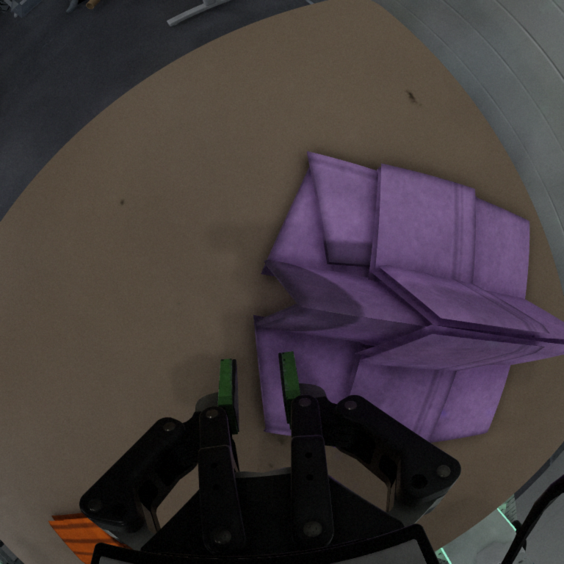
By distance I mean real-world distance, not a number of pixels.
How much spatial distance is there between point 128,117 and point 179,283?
14.4cm

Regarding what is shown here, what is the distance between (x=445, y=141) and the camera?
0.174m

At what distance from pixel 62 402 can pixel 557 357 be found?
0.492 meters

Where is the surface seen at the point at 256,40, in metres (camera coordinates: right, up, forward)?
(-0.021, 0.203, 0.170)

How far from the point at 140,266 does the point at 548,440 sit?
0.477 metres

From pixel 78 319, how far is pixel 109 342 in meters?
0.035

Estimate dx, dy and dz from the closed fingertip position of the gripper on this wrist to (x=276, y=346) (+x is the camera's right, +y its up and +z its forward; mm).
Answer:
(10, 11, 16)

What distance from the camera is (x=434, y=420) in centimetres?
16.4

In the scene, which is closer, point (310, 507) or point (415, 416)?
point (310, 507)

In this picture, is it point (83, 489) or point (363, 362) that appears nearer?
point (363, 362)

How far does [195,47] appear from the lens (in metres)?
1.033

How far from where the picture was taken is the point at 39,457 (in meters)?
0.182

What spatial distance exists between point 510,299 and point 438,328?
0.121 m

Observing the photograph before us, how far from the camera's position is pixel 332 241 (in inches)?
6.57

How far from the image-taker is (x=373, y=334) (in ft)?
0.433

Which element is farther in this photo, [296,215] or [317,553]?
[296,215]

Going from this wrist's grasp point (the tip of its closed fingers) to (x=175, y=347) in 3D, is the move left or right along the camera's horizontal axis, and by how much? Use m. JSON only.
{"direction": "left", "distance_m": 0.061}

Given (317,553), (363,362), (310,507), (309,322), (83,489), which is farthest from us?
(83,489)

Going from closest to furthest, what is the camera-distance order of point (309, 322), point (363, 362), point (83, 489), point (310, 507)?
point (310, 507)
point (309, 322)
point (363, 362)
point (83, 489)

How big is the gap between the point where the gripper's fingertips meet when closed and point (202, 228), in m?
0.097

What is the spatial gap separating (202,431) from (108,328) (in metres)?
0.130

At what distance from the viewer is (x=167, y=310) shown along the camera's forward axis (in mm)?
177

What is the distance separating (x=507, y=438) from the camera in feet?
0.609

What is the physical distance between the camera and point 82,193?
0.173 meters

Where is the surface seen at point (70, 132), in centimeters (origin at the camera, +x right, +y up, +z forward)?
(-114.4, 81.0, 104.2)

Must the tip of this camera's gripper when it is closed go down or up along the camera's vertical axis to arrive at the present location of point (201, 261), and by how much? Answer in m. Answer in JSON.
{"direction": "up", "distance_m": 0.064}

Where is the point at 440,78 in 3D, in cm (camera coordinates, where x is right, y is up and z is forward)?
(14.1, 18.2, 17.2)
